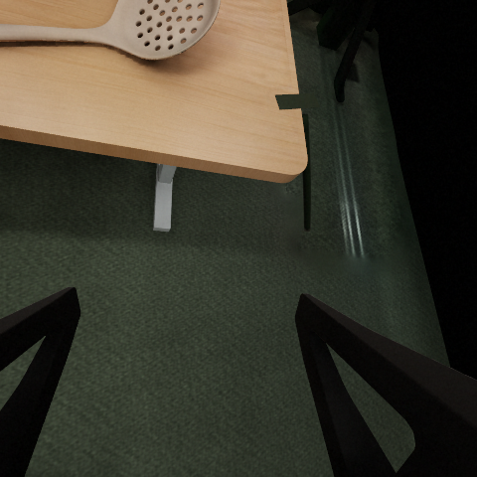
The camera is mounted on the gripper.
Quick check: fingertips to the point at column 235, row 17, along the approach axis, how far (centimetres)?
About 32.8 cm along the axis.

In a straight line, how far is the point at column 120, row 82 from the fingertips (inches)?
Estimated at 9.1 in.

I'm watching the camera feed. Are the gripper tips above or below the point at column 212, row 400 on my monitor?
The gripper tips appear above the point at column 212, row 400 in the 2D image.

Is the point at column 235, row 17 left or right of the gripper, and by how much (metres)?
My estimate is 0.046 m to the right.

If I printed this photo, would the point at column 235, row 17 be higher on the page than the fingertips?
Yes.

